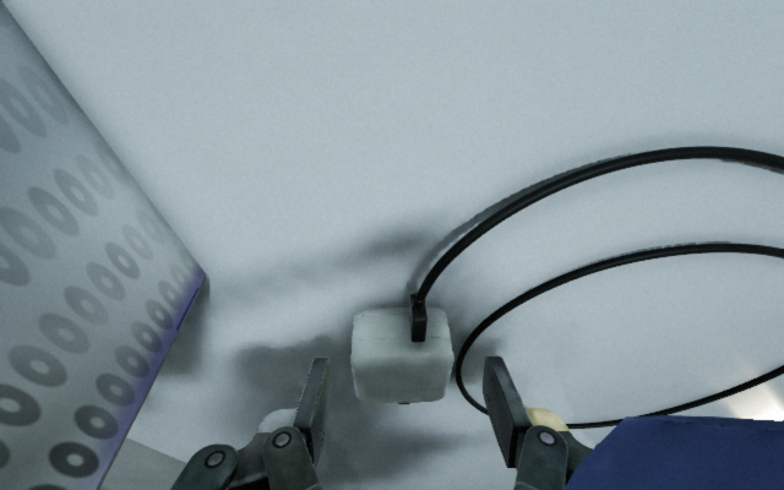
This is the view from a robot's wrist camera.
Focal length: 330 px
Input: What is the projected distance from the fingertips to the spot at pixel (x=752, y=388) along the approach direction? Roughly is fine.
Output: 0.05 m
Input: how far r the fingers from the spot at pixel (x=782, y=393)
Roughly is fine.
Output: 0.28 m
Input: Which way is the spot at pixel (x=752, y=388) from the gripper, left or right?
Output: right
